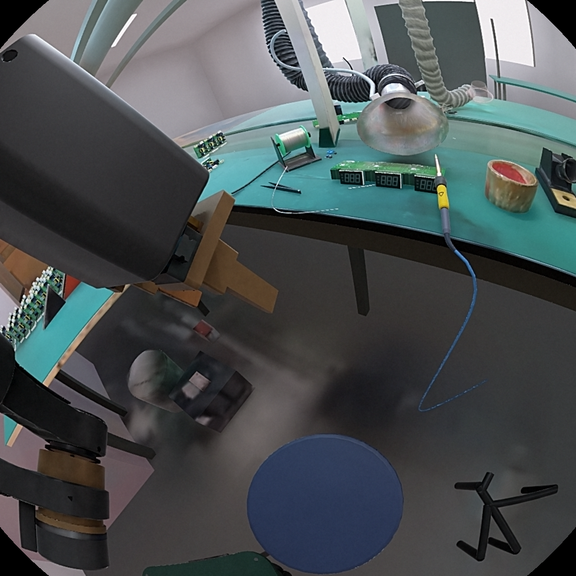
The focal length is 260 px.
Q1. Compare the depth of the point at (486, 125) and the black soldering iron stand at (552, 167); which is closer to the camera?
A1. The black soldering iron stand at (552, 167), by the look of it.

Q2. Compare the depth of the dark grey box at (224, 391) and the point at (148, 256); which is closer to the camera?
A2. The point at (148, 256), by the look of it.

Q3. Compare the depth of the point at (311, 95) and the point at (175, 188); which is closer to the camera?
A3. The point at (175, 188), by the look of it.

